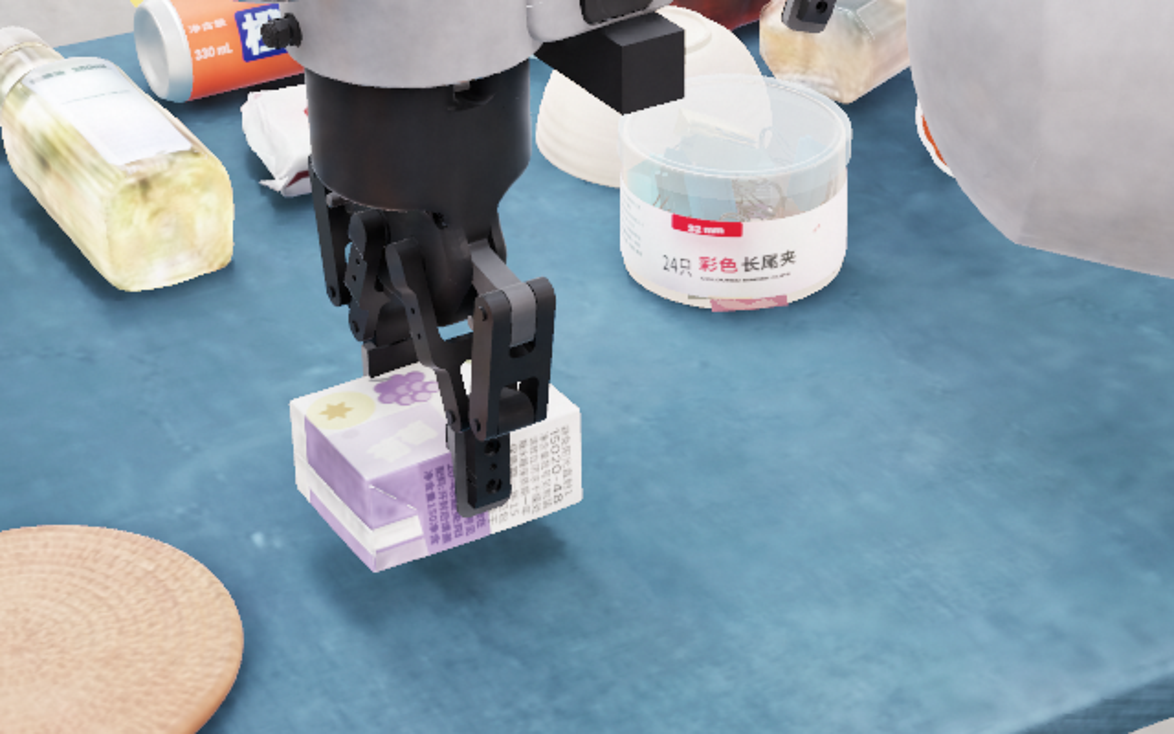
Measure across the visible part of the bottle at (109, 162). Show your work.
Physical size ≈ 7.2 cm
Endpoints: (49, 214), (169, 111)
Size in pixels = √((169 - 49)² + (214 - 111)²) = 158 px
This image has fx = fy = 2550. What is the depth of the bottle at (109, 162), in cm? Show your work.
Distance = focal length · physical size / size in pixels = 2550 · 7.2 / 158 = 116.2 cm
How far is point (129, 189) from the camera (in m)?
1.092
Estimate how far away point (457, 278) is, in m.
0.849
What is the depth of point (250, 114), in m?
1.220
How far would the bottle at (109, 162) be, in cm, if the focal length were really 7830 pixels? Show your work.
Distance = focal length · physical size / size in pixels = 7830 · 7.2 / 158 = 356.8 cm
